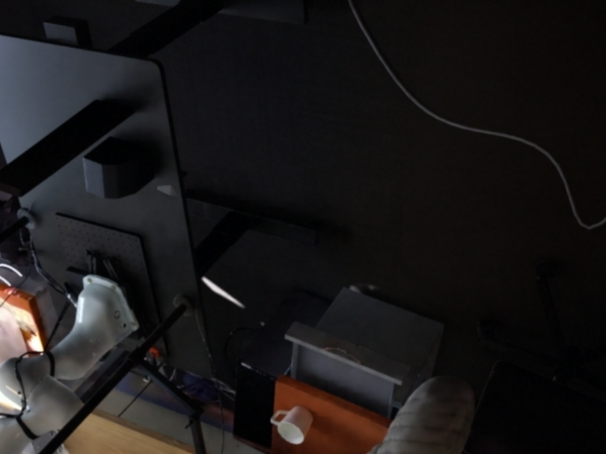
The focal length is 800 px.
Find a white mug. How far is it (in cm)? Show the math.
Pixel: (296, 434)
Endpoints: (274, 413), (308, 430)
Size in the image = √((308 - 274)² + (430 - 413)²) = 38 px
Physical size ≈ 12.4 cm
Distance = focal length · physical size / size in the image = 800 · 12.4 / 38 = 261.1 cm
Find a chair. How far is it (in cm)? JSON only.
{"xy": [506, 432], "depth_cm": 233.4}
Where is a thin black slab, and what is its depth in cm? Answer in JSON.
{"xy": [72, 142], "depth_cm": 175.5}
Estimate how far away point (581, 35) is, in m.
2.061
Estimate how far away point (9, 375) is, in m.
2.104
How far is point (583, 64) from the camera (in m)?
2.103
